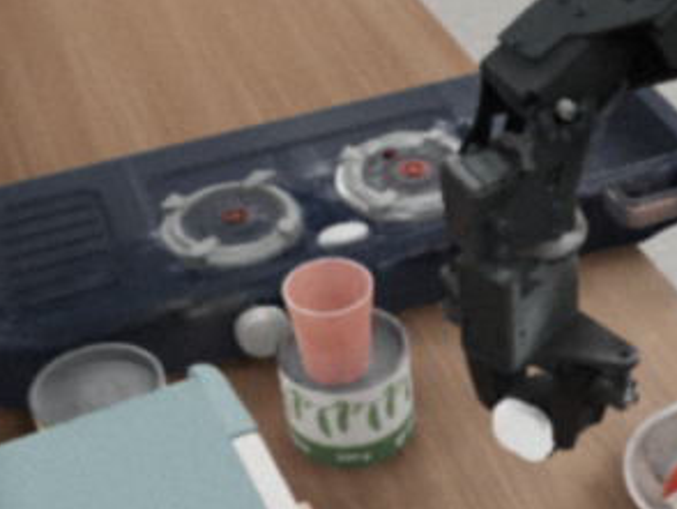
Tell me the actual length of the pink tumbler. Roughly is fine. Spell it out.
Six centimetres.
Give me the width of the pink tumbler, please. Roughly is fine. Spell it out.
Four centimetres.
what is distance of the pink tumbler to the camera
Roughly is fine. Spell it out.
Seventy-two centimetres.
